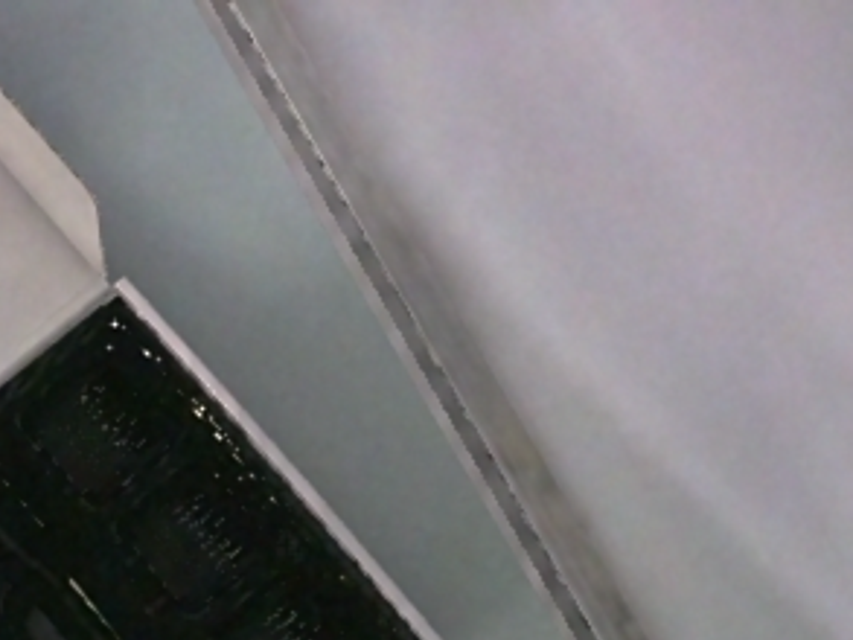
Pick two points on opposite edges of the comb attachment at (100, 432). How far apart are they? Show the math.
Physical span: about 4.5 cm
Opposite edges: (61, 466), (140, 398)
Apparent span = sqrt((140 - 61)^2 + (466 - 398)^2) = 104 px
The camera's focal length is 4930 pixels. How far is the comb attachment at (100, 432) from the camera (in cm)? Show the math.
Depth = focal length * physical span / apparent span = 4930 * 4.5 / 104 = 213.3 cm
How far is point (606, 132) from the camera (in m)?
1.699
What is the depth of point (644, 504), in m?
1.985
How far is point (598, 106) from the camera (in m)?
1.690
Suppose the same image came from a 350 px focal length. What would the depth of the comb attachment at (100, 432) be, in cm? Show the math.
Depth = focal length * physical span / apparent span = 350 * 4.5 / 104 = 15.1 cm
